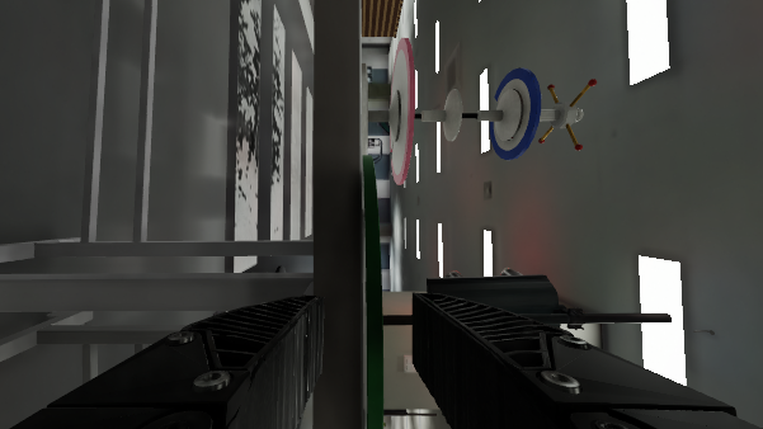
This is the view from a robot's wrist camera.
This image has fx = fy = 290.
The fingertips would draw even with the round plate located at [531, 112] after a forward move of 0.272m.
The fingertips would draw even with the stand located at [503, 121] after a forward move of 0.323m.
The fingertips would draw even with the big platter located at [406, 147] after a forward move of 0.252m.
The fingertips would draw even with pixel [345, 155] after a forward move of 0.030m.
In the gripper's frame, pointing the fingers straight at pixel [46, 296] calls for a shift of 0.290m to the left and 0.021m down.
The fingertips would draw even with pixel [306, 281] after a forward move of 0.161m.
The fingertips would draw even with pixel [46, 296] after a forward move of 0.163m.
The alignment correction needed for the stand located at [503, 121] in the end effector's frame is 0.228m to the right and 0.213m up.
